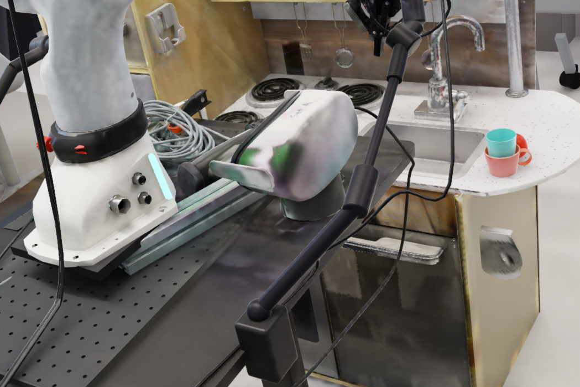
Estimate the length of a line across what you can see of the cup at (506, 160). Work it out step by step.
Real span ≈ 7.4 cm
Opposite edges: (486, 162), (531, 159)
Apparent span = √((531 - 486)² + (162 - 159)²) = 45 px
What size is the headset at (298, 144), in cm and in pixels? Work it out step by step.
Real span ≈ 18.3 cm
Opposite edges: (250, 190), (349, 97)
Apparent span = √((349 - 250)² + (190 - 97)²) = 136 px
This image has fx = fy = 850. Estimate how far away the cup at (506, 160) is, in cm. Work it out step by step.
Depth = focal length · real span / apparent span = 850 · 7.4 / 45 = 139.8 cm
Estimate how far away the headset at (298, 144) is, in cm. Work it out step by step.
Depth = focal length · real span / apparent span = 850 · 18.3 / 136 = 114.4 cm
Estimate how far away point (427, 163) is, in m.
1.646
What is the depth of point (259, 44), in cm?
196.1
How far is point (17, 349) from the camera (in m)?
1.038
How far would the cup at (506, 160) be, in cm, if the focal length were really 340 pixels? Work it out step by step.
Depth = focal length · real span / apparent span = 340 · 7.4 / 45 = 55.9 cm
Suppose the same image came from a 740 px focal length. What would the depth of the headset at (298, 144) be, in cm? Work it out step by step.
Depth = focal length · real span / apparent span = 740 · 18.3 / 136 = 99.6 cm
